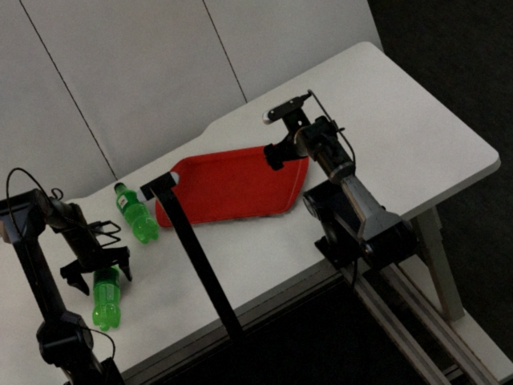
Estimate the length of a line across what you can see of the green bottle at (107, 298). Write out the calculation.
True span: about 5.8 cm
Edge pixels: (93, 298), (119, 298)
Apparent span = 119 - 93 = 26 px
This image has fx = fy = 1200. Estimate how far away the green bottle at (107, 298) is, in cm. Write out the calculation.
Depth = focal length * true span / apparent span = 1200 * 5.8 / 26 = 267.7 cm
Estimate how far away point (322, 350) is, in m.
2.395
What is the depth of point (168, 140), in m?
3.184
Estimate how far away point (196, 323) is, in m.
2.631
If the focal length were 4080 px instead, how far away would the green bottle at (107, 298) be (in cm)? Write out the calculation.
Depth = focal length * true span / apparent span = 4080 * 5.8 / 26 = 910.2 cm
